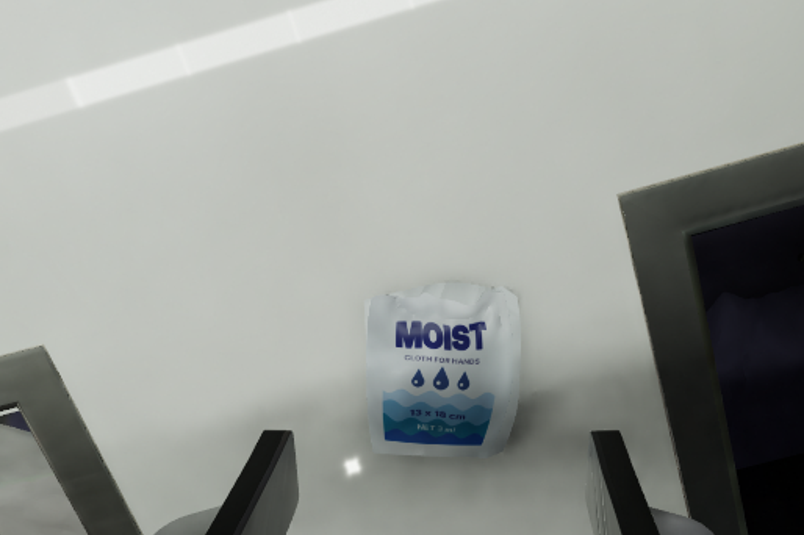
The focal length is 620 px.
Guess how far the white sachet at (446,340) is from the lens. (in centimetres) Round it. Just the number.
19
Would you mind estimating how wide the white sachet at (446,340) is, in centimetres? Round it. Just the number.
5
